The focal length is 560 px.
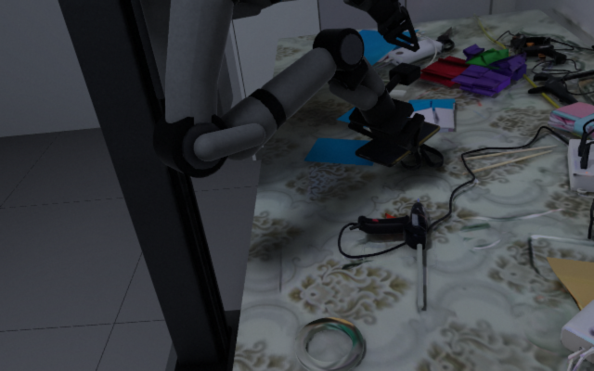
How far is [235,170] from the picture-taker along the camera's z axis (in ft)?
8.867

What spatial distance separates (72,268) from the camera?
219.9cm

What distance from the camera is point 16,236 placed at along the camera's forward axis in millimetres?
2430

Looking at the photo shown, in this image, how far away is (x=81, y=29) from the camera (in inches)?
35.87

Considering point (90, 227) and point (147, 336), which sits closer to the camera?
point (147, 336)

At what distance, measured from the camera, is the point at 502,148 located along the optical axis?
113.1 centimetres

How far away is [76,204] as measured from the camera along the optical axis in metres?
2.601

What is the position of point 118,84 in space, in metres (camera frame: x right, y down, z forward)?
(-0.306, -0.172, 0.963)

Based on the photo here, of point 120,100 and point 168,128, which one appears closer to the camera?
point 168,128

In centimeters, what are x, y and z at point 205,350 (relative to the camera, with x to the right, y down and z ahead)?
(-21.4, 38.6, 131.9)

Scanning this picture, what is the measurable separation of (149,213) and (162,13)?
412 mm

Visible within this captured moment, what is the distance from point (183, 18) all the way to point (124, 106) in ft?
1.121

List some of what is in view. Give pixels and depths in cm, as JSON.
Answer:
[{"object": "purple folded paper", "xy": [517, 69], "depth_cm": 141.1}, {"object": "tape roll", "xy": [324, 326], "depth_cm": 78.7}]

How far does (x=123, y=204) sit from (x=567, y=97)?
192.3 centimetres

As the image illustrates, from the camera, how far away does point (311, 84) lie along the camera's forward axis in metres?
0.827

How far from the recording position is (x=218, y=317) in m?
1.323

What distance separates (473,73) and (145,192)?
851 millimetres

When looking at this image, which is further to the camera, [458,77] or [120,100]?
[458,77]
